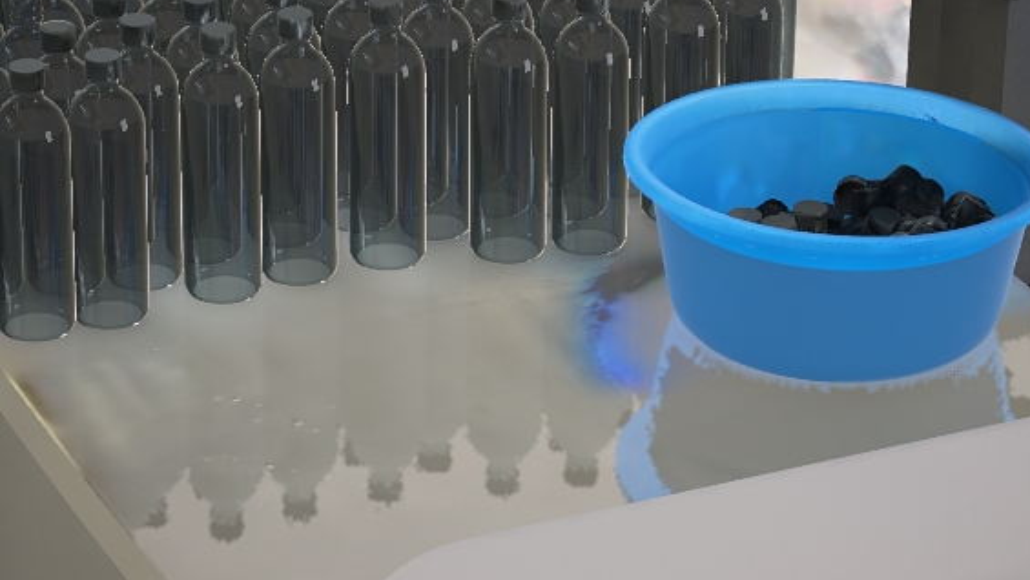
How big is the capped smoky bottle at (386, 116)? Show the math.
Actual size ≈ 20.3 cm
Opposite edges: (386, 25), (386, 269)
Size in pixels = 269 - 25 = 244 px
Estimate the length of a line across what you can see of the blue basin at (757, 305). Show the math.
Actual size ≈ 28.4 cm
Opposite edges: (658, 230), (1024, 230)
Size in pixels = 1024 - 658 = 366 px
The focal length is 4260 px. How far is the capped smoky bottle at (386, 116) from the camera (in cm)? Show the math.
Depth = focal length · actual size / size in pixels = 4260 · 20.3 / 244 = 354.4 cm
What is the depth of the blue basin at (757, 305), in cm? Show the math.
Depth = focal length · actual size / size in pixels = 4260 · 28.4 / 366 = 330.6 cm
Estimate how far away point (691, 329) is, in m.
3.32
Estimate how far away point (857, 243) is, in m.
3.17
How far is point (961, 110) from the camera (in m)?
3.44
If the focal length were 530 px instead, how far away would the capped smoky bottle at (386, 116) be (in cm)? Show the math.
Depth = focal length · actual size / size in pixels = 530 · 20.3 / 244 = 44.1 cm
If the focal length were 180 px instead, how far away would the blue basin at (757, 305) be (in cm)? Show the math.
Depth = focal length · actual size / size in pixels = 180 · 28.4 / 366 = 14.0 cm
